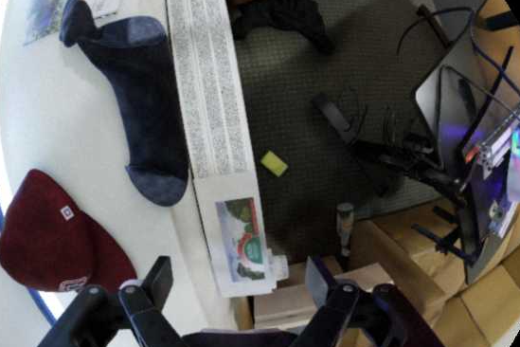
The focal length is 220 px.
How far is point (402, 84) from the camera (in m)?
0.887
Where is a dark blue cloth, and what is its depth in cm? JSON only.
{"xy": [166, 178], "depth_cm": 22.5}
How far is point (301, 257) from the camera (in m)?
1.133
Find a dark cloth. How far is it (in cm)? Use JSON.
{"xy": [297, 8], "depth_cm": 81.2}
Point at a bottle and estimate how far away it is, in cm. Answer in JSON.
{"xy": [345, 218], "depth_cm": 98.5}
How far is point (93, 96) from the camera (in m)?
0.231
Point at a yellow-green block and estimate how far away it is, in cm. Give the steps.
Position in the image: (277, 164)
Edge pixels: (264, 155), (283, 171)
Span in the image = sqrt((283 - 264)**2 + (171 - 155)**2) = 25 px
Real span ~ 11.3 cm
Depth = focal length * real span / span in the image = 220 * 11.3 / 25 = 99.4 cm
